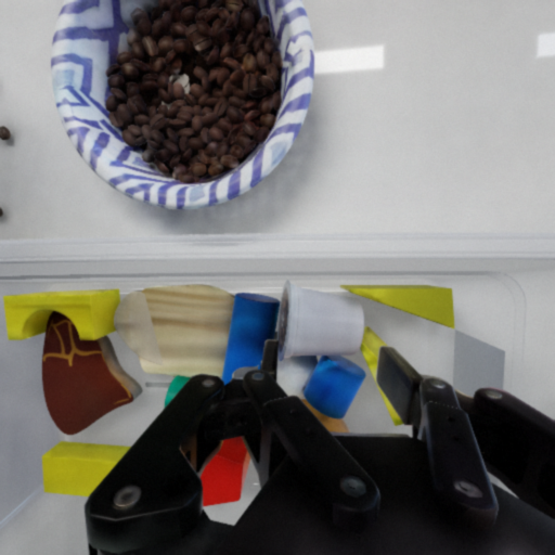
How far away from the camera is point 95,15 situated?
0.170m

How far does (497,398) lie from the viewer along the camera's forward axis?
0.110 meters

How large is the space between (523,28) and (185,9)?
20.4 centimetres

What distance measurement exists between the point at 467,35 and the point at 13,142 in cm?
31.6

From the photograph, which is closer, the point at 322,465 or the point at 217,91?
the point at 322,465

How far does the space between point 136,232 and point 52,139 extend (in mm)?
89

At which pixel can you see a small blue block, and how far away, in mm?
(339,374), 179 mm

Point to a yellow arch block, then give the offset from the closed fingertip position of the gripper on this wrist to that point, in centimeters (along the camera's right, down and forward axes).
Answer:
(100, 309), offset (-14.3, -2.3, 2.7)

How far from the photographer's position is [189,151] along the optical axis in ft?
0.630

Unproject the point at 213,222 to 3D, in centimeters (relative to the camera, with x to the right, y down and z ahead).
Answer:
(-4.5, -3.9, 20.8)

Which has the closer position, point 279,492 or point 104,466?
point 279,492

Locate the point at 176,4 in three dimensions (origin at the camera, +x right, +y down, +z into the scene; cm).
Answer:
(-6.1, -16.4, 17.8)

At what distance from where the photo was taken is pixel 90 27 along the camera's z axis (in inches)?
6.75

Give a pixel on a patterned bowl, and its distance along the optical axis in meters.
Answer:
(93, 93), 0.182 meters

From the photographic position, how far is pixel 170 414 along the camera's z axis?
91 millimetres

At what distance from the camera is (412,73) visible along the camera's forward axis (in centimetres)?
18.8

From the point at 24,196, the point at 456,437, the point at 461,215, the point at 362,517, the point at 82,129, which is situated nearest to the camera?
the point at 362,517

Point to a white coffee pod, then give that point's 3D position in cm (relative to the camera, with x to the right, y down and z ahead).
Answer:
(315, 328), at (2.1, 2.8, 16.3)

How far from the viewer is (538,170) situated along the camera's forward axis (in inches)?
7.35

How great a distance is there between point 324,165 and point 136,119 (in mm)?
126

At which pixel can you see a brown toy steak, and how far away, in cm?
[89,389], 21.0 cm

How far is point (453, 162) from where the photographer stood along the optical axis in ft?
0.625
